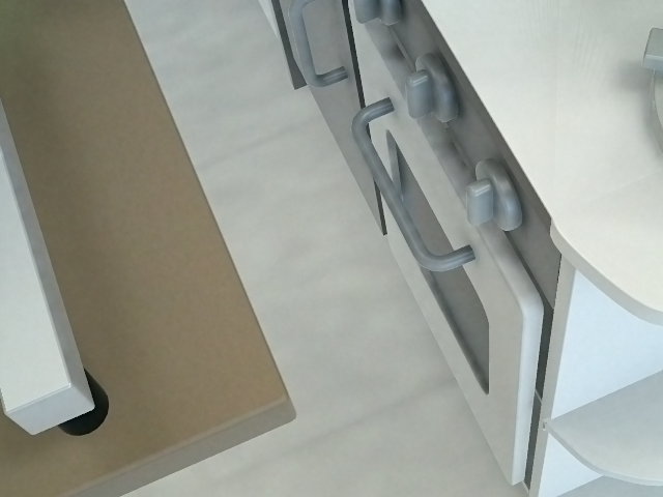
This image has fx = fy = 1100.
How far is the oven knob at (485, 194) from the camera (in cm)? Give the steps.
Real size: about 2.4 cm
Edges: (466, 194), (516, 194)
Size in the image = 516 - 466 = 50 px
Depth = focal length * real size / size in the image = 1100 * 2.4 / 50 = 52.8 cm
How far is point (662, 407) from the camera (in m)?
0.659
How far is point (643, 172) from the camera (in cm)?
47.0
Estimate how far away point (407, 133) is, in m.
0.656
